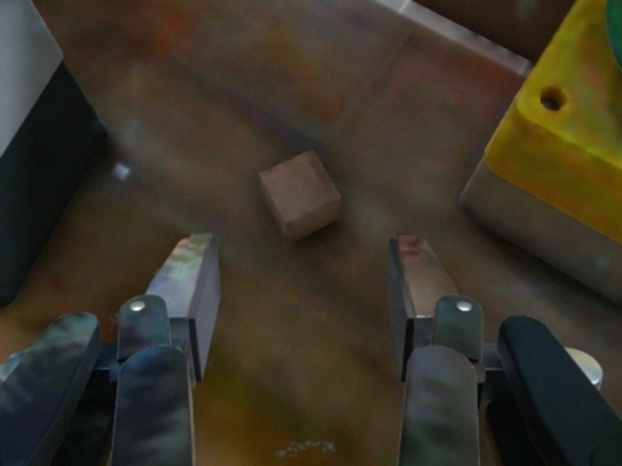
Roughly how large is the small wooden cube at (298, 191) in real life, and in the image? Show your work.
Actual size ≈ 2.6 cm
Opposite edges: (284, 162), (317, 229)
Apparent size = √((317 − 284)² + (229 − 162)²) = 75 px
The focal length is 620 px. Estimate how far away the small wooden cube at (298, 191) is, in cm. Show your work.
Depth = focal length × actual size / apparent size = 620 × 2.6 / 75 = 21.5 cm
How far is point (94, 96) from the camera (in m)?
0.228
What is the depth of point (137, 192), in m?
0.215
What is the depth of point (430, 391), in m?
0.088
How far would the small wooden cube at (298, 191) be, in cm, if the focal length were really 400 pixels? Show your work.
Depth = focal length × actual size / apparent size = 400 × 2.6 / 75 = 13.9 cm
